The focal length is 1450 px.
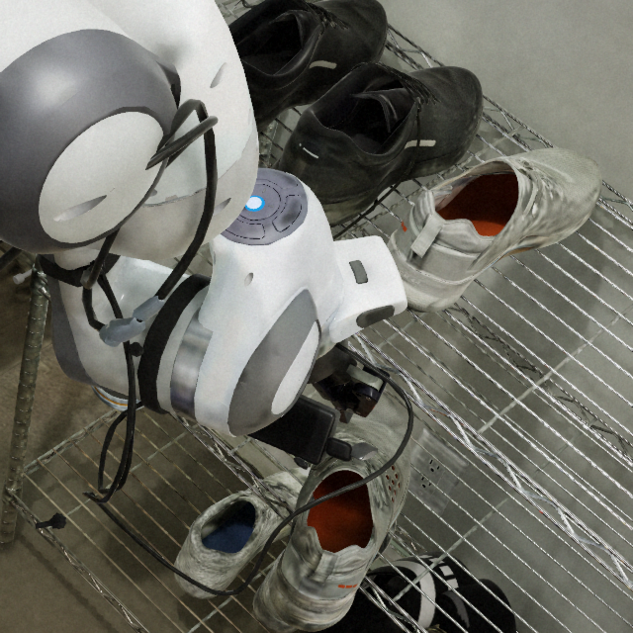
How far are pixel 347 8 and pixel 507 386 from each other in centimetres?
56.2

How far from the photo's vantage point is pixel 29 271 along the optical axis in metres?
2.391

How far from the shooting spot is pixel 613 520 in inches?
73.39

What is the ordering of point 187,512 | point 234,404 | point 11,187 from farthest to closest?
point 187,512 > point 234,404 > point 11,187

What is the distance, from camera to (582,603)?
1975mm

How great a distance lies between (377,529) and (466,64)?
0.570m

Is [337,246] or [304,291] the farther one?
[337,246]

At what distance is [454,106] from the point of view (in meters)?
1.514

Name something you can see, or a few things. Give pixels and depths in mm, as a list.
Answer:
- black sneaker [360, 154]: 1364 mm
- metal wire shoe rack [629, 566]: 1231 mm
- white sneaker [450, 253]: 1322 mm

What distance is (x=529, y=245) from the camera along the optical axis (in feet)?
4.733

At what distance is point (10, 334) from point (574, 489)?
985 mm

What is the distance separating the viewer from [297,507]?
144.2cm

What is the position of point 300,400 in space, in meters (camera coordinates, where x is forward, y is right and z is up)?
(1.099, -0.012, -0.063)

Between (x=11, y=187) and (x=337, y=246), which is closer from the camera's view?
(x=11, y=187)

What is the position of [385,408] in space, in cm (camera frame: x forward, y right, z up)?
(159.8, 7.6, -10.2)

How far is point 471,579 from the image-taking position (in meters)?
1.968

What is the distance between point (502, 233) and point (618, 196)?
10.90 inches

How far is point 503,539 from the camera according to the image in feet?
6.618
